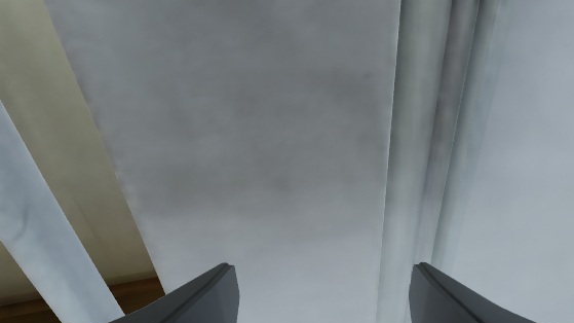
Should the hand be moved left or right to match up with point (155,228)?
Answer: Left.
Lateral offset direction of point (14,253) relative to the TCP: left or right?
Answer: Left.
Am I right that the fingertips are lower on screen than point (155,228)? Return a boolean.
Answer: True.
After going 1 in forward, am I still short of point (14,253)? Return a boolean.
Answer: True
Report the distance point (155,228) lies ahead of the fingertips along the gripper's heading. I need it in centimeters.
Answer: 3.0 cm.
